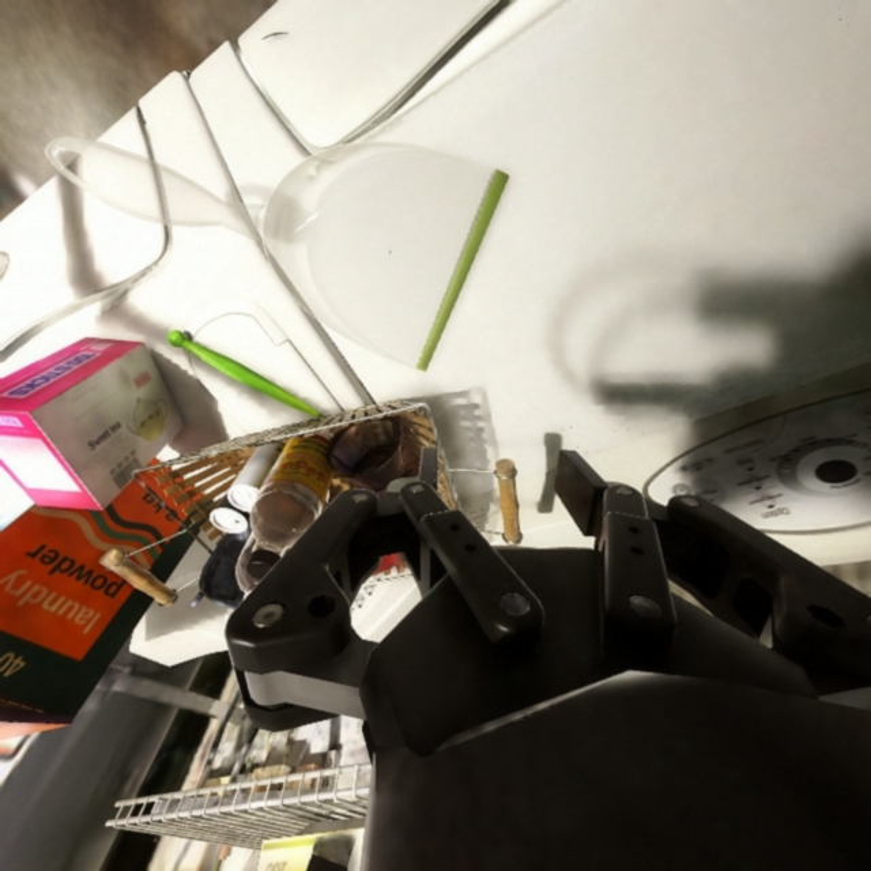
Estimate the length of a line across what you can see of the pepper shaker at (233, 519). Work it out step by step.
Physical span ≈ 4.3 cm
Opposite edges: (217, 504), (244, 530)
Span in the image = √((244 − 217)² + (530 − 504)²) = 37 px
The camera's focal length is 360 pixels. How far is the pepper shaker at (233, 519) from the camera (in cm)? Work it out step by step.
Depth = focal length × physical span ÷ span in the image = 360 × 4.3 ÷ 37 = 41.8 cm
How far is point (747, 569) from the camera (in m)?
0.094
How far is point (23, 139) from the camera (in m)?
1.016
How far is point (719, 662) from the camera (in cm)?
6.6
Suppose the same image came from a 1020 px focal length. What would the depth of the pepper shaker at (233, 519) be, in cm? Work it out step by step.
Depth = focal length × physical span ÷ span in the image = 1020 × 4.3 ÷ 37 = 118.5 cm
